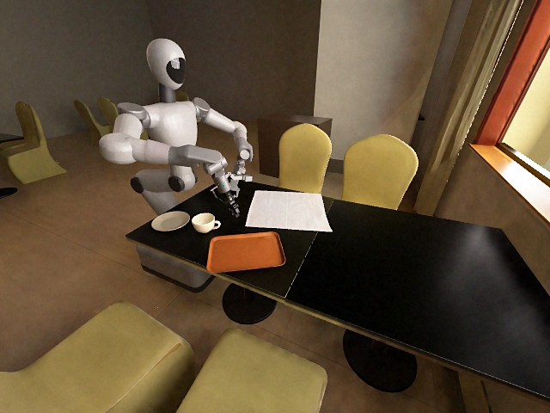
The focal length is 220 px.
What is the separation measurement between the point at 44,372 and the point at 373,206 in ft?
5.223

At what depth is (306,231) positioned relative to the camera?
3.567 feet

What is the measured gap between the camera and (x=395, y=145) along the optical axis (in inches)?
56.65

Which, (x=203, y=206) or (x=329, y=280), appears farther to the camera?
(x=203, y=206)

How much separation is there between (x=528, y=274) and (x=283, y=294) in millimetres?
916

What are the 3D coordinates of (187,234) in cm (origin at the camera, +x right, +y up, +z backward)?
(-40.9, -13.1, -105.2)

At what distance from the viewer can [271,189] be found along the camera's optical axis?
1485 mm

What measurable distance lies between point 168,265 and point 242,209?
686 millimetres

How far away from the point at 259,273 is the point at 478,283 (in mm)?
785

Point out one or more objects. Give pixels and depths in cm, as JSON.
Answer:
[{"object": "orange tray", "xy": [240, 252], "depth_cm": 94.3}, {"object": "white cup", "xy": [200, 219], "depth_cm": 109.2}, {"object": "chair", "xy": [298, 169], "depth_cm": 191.9}, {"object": "white cloth napkin", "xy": [277, 202], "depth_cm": 132.6}, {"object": "plate", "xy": [171, 223], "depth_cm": 111.8}]

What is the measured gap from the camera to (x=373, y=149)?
151.4cm

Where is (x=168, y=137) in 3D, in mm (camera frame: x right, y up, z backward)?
(-544, 355, -1151)

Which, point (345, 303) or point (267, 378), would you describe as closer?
point (345, 303)

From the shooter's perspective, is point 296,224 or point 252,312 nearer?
point 296,224

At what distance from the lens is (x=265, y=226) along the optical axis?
3.636 ft

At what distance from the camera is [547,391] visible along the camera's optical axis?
1.705 ft

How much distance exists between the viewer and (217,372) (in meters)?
0.808

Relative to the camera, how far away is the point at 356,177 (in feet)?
5.299
